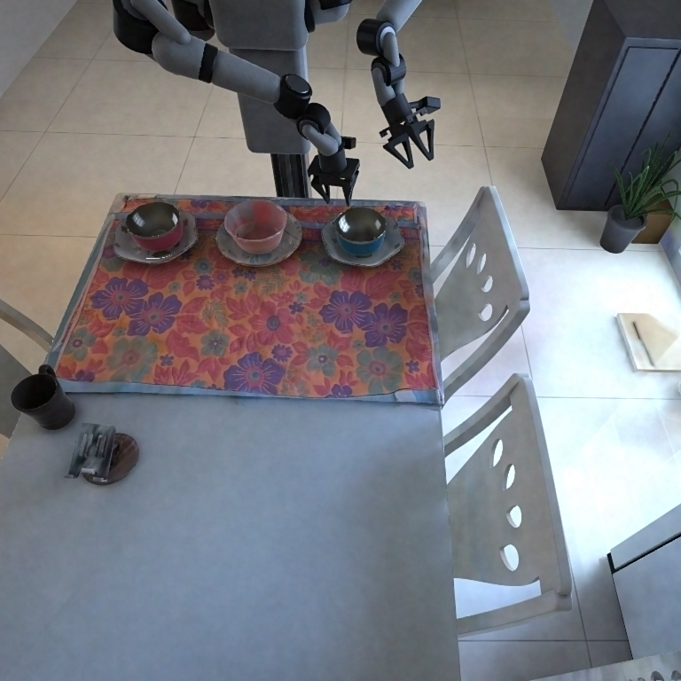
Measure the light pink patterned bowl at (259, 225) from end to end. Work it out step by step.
Actual span ≈ 14.1 cm
Opposite edges: (226, 215), (282, 234)
Span in the image = √((282 - 226)² + (234 - 215)²) = 59 px
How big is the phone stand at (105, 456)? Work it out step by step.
Actual span ≈ 10.4 cm
Opposite edges: (74, 447), (134, 466)
Span in the image = √((134 - 74)² + (466 - 447)²) = 63 px
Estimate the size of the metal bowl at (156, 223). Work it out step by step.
Actual span ≈ 12.7 cm
Opposite edges: (125, 226), (182, 226)
Span in the image = 182 - 125 = 57 px
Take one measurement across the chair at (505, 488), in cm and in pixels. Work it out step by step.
Actual span ≈ 37.9 cm
Opposite edges: (498, 390), (516, 626)
Span in the image = √((516 - 498)² + (626 - 390)²) = 237 px
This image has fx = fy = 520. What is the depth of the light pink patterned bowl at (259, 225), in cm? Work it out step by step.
Distance from the camera = focal length × actual span / span in the image = 520 × 14.1 / 59 = 124.3 cm
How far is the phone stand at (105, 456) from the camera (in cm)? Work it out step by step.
Distance from the camera = focal length × actual span / span in the image = 520 × 10.4 / 63 = 85.8 cm
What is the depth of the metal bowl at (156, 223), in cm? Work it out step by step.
Distance from the camera = focal length × actual span / span in the image = 520 × 12.7 / 57 = 115.9 cm
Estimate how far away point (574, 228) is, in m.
2.481
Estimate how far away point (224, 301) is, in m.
1.161
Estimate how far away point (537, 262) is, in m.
2.335
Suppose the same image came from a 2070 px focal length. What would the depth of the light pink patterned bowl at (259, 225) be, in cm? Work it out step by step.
Distance from the camera = focal length × actual span / span in the image = 2070 × 14.1 / 59 = 494.7 cm
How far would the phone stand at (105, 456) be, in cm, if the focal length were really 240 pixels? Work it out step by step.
Distance from the camera = focal length × actual span / span in the image = 240 × 10.4 / 63 = 39.6 cm
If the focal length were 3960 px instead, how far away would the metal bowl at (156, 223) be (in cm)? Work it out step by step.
Distance from the camera = focal length × actual span / span in the image = 3960 × 12.7 / 57 = 882.3 cm
